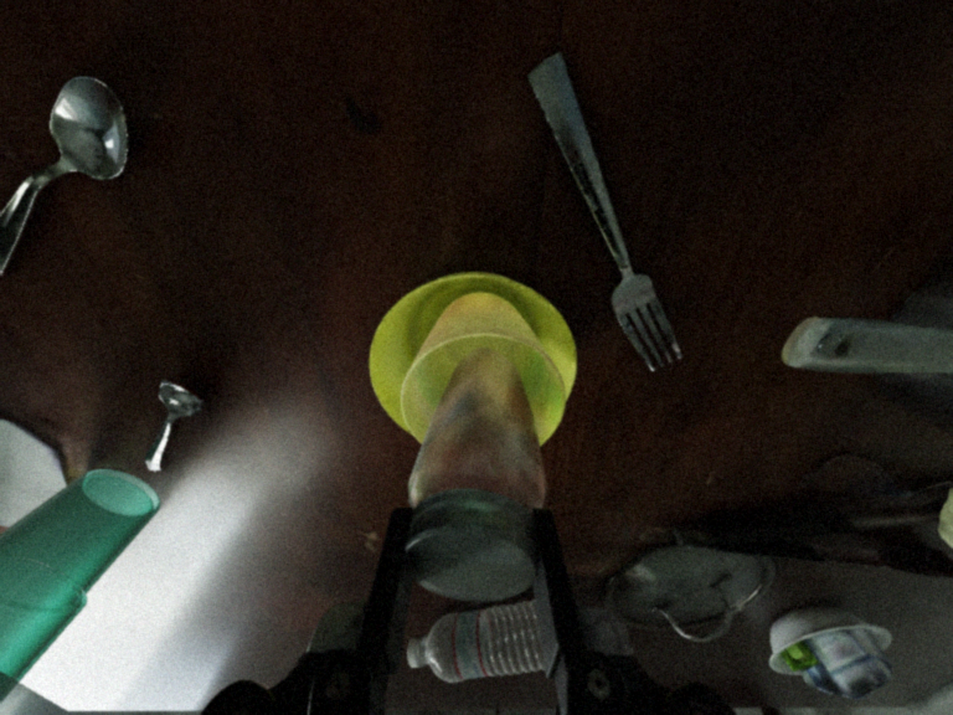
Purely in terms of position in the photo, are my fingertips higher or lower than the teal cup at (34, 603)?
higher
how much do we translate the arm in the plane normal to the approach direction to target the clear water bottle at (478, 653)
right: 0.1 in, down: 14.3 in
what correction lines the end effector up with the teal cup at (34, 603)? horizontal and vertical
left: 11.4 in, down: 5.7 in
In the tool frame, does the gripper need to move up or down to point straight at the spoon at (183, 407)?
down
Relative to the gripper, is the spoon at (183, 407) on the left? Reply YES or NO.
YES
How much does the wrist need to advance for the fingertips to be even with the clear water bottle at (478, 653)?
approx. 3.3 in
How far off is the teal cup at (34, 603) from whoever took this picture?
approx. 8.6 in
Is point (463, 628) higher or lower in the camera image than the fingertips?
lower
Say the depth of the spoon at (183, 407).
approx. 10.2 in
